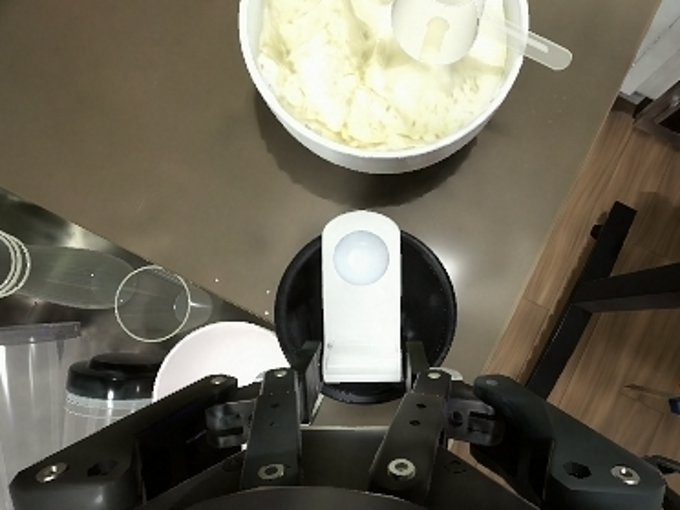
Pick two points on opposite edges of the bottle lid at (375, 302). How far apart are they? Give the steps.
Physical span ~ 8.0 cm
Opposite edges: (318, 360), (430, 248)
Span in pixels = sqrt((430 - 318)**2 + (360 - 248)**2) = 158 px
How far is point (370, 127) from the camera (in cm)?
22.9
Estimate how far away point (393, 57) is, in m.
0.23
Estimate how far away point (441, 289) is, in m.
0.19
